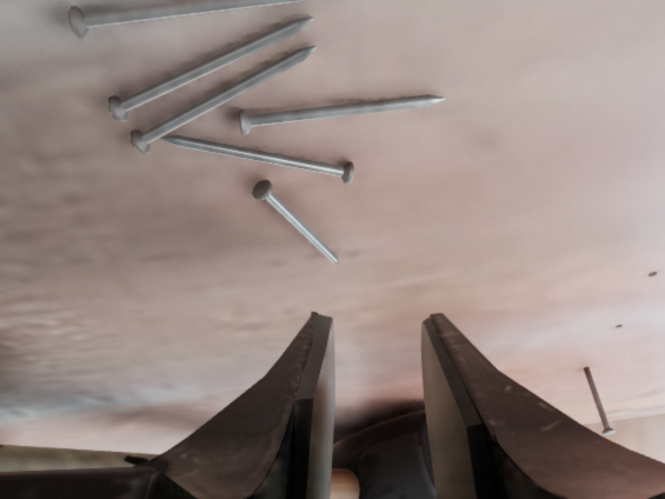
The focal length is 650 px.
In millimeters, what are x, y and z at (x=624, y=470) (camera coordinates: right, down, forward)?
(30, 23, 65)

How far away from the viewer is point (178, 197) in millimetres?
139

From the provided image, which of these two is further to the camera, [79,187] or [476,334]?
[476,334]

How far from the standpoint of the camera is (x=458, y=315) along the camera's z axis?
0.20 m

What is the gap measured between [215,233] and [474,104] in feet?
0.22

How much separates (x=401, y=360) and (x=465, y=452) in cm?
14.1

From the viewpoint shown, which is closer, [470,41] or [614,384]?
[470,41]

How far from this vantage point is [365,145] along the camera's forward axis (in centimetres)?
13.1

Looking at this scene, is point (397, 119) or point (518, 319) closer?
point (397, 119)

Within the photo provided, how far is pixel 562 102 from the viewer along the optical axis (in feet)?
0.41

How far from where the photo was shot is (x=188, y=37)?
4.14 inches

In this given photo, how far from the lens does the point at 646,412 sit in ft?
1.04

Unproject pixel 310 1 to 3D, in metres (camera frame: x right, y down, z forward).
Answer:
(-0.003, -0.039, 0.102)

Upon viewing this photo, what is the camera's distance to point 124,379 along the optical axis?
0.708 ft

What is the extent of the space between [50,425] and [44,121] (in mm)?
163

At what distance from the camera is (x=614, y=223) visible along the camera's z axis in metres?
0.17
